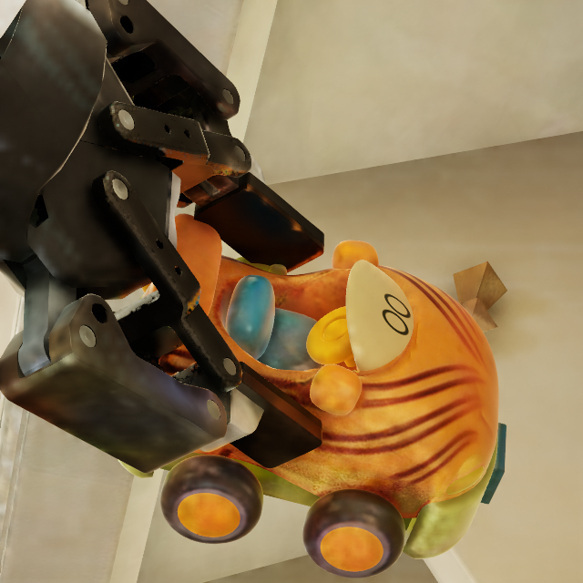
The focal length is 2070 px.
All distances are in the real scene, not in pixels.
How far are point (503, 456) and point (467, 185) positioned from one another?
0.34 metres

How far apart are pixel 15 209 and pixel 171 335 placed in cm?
6.5

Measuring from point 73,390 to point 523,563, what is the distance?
31.1 cm

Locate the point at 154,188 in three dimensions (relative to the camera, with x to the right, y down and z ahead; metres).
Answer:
(-0.038, -0.029, 0.572)

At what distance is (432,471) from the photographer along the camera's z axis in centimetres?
59.6

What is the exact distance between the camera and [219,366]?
558 mm

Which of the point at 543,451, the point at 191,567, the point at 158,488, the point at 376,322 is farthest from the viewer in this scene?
the point at 191,567

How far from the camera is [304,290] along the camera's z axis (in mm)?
634

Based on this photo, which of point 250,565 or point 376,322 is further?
point 250,565

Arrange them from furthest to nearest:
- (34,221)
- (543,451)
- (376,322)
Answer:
1. (543,451)
2. (376,322)
3. (34,221)

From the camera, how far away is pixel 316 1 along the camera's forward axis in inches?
33.82

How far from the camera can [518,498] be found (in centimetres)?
81.0

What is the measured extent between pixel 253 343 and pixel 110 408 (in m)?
0.09

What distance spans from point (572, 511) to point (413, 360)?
23.2 centimetres

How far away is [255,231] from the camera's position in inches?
24.72

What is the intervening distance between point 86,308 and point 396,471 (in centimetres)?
12.0

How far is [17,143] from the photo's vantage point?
51.1 centimetres

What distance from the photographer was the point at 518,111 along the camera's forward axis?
0.97 metres

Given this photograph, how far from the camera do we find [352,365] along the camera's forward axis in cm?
61.9

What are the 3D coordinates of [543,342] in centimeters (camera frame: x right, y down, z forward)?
(10.7, 2.2, 88.2)

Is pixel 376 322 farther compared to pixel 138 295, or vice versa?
pixel 138 295

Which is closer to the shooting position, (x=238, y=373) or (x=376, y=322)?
(x=238, y=373)

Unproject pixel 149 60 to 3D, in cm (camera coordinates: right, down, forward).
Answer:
(-4.2, -6.9, 61.6)
